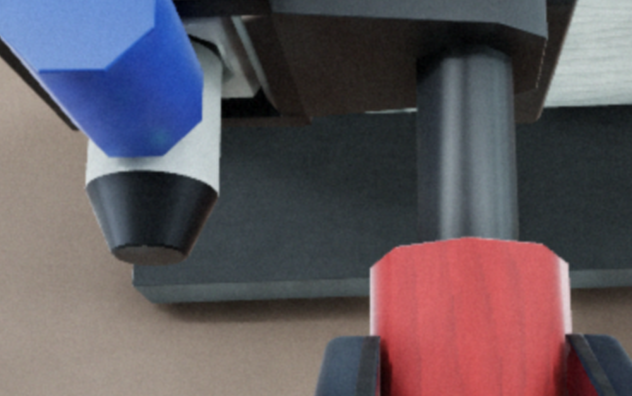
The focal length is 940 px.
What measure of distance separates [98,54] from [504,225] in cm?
4.8

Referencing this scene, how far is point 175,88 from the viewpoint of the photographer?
0.102 meters

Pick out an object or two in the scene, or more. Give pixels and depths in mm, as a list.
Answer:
- blue octagonal cylinder [143, 54]: 93 mm

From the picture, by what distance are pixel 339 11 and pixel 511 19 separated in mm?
20

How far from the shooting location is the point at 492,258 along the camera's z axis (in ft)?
0.328

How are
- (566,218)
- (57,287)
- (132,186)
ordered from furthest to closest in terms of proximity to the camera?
(57,287), (566,218), (132,186)

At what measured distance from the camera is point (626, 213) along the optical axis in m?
0.257

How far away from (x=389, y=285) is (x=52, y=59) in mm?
42

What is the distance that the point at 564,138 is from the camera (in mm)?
267

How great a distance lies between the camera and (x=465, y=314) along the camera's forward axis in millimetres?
98

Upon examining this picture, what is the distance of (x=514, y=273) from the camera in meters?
0.100

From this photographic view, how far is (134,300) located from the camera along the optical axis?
0.933ft

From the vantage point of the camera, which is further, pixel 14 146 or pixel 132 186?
pixel 14 146

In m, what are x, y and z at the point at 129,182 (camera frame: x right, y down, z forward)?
(-0.022, -0.002, 0.111)

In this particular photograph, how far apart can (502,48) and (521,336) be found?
1.46 inches

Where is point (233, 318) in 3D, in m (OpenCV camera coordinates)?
(-0.024, 0.036, 0.280)

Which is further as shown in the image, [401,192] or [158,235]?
[401,192]

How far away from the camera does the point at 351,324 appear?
10.83 inches
